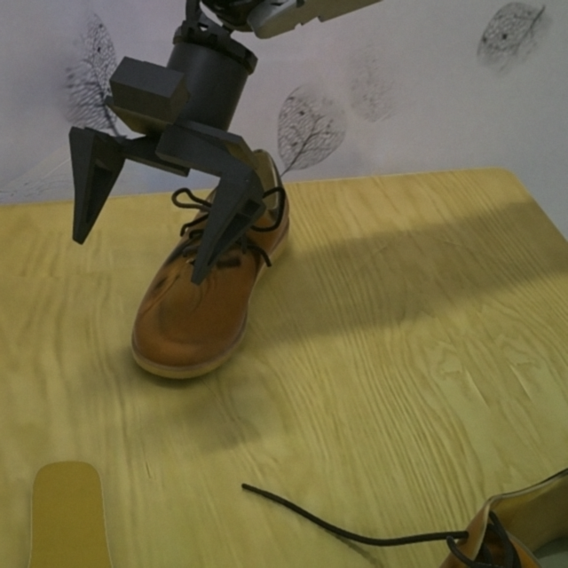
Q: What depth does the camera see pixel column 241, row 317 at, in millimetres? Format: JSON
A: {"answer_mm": 981}
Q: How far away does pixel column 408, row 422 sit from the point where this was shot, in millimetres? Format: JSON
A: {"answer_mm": 923}
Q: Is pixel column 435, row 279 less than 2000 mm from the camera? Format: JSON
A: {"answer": true}
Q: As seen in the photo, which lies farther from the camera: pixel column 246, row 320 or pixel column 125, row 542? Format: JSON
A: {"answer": "pixel column 246, row 320"}
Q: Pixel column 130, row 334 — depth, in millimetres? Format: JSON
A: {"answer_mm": 995}
